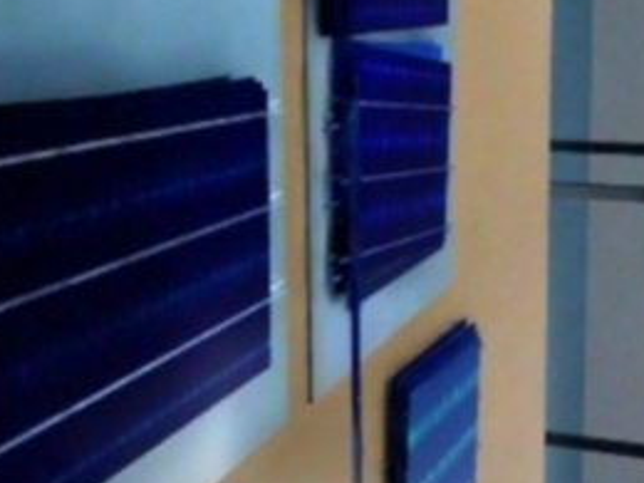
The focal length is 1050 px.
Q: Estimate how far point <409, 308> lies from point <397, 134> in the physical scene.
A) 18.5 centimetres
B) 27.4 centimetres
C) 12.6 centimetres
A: C
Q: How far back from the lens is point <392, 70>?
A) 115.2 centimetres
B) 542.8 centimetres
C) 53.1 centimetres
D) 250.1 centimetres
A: C
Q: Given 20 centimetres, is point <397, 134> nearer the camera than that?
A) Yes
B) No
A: B
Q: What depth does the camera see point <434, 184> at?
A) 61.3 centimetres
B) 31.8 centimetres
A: A
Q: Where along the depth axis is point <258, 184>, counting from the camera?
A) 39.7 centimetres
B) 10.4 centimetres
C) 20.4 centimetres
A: A
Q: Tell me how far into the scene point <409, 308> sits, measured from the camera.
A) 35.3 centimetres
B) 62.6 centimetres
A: B
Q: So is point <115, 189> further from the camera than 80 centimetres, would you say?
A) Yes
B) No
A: B
